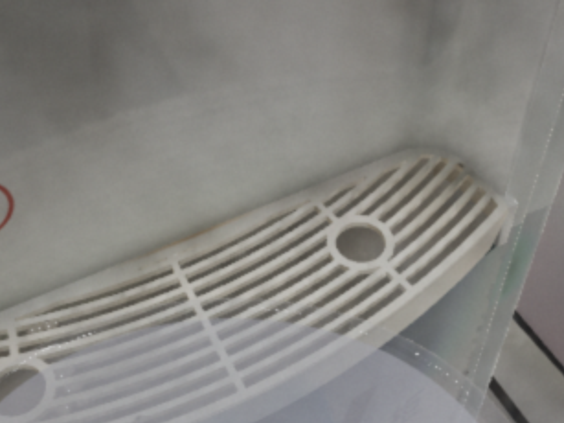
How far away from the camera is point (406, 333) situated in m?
0.344

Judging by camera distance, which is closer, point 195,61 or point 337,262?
point 195,61

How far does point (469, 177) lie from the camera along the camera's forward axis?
1.096 ft

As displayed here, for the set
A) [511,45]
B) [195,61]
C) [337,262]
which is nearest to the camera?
[195,61]

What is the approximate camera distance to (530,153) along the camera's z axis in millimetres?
314

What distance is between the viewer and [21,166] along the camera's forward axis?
0.850 ft

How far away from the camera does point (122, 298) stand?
0.302 meters

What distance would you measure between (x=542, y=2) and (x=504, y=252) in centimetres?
12.4

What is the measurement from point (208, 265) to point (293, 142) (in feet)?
0.162

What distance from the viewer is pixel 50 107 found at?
0.249m

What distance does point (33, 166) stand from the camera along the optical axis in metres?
0.261

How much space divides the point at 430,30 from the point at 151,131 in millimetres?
96

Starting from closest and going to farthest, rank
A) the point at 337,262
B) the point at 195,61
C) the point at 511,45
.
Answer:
the point at 195,61
the point at 511,45
the point at 337,262

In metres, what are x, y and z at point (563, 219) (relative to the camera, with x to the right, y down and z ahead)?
(0.216, 0.006, 0.708)

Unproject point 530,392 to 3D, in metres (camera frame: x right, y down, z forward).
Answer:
(0.246, 0.179, 0.917)

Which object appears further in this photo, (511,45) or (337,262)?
(337,262)

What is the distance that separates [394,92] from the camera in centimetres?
31.5

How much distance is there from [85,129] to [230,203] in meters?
0.070

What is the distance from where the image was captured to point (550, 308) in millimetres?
776

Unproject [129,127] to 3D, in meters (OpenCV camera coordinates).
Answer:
(-0.044, -0.024, 0.268)

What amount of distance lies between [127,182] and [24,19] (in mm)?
72

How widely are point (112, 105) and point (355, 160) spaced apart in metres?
0.105
